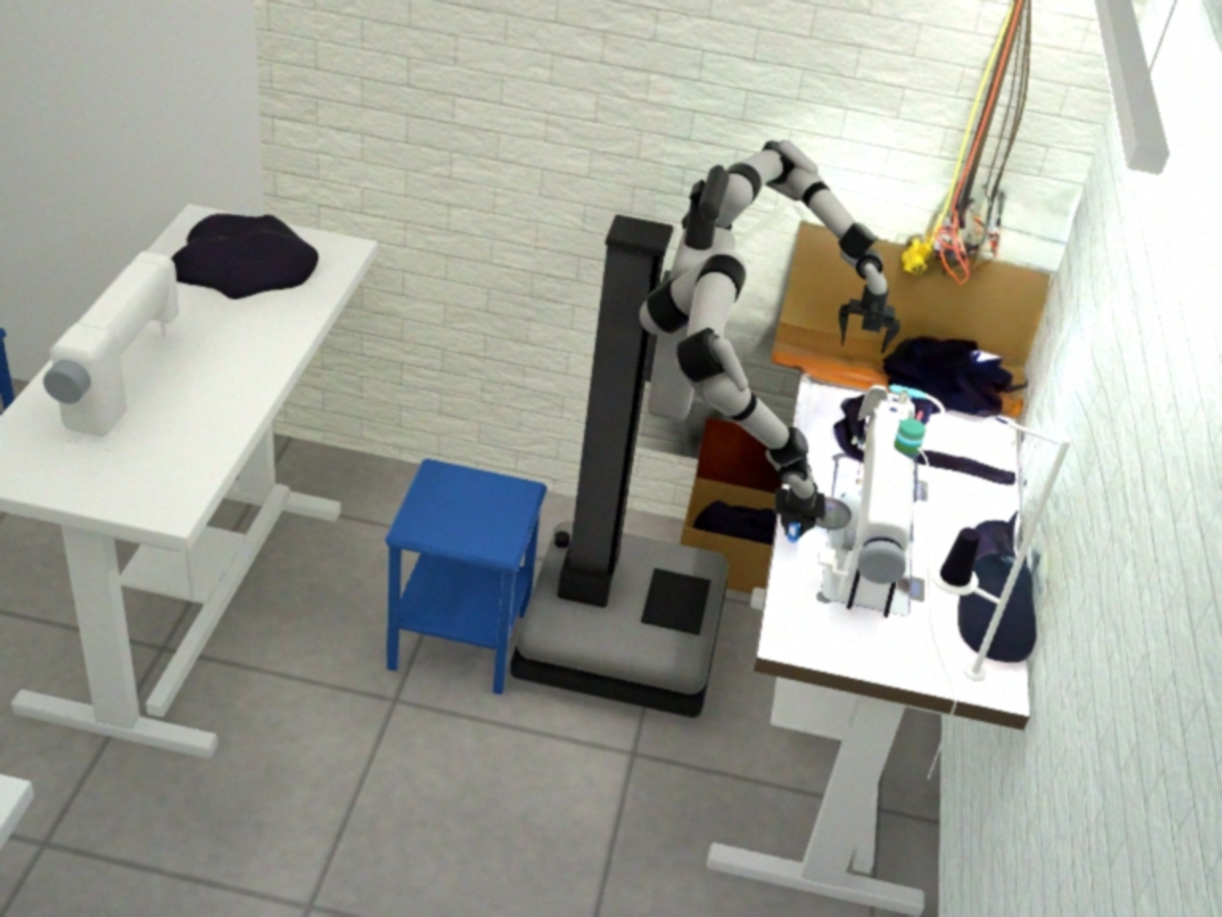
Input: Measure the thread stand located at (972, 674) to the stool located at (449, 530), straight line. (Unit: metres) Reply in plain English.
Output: That's roughly 1.25 meters.
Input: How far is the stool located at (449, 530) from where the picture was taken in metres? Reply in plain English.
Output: Looks like 3.37 meters.
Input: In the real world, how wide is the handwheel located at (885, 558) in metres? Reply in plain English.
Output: The handwheel located at (885, 558): about 0.09 meters.
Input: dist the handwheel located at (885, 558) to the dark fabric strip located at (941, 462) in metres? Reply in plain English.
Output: It's about 0.62 meters.
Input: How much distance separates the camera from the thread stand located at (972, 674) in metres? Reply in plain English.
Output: Maybe 2.78 meters.
